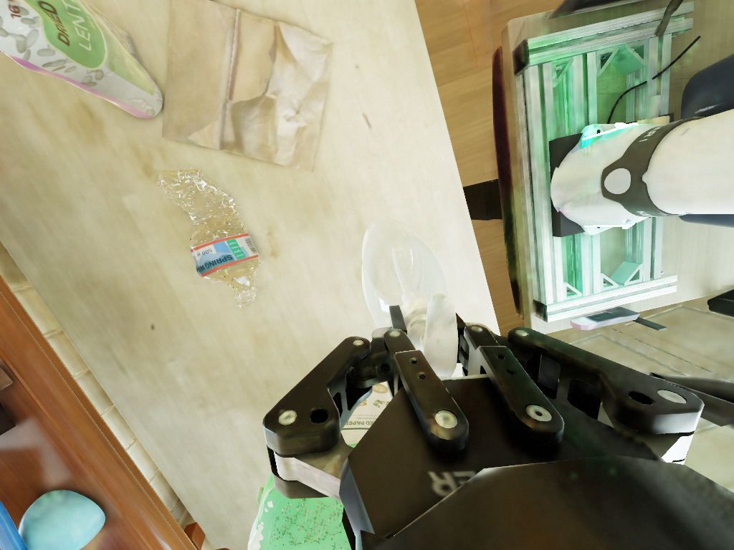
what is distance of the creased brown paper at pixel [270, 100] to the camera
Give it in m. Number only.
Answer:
0.341
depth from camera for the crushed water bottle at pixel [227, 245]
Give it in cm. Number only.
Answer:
34.2
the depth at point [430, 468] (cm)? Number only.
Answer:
6.4
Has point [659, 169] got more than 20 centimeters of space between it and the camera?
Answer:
Yes
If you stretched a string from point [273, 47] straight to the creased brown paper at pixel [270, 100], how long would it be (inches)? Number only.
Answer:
2.4
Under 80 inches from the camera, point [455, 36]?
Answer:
Yes
